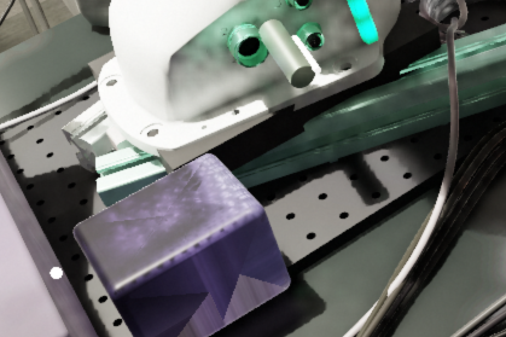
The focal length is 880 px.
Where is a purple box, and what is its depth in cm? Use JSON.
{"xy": [219, 267], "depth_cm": 48.0}
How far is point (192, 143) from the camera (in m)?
0.553
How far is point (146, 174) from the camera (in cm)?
57.2
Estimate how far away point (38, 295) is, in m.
0.383
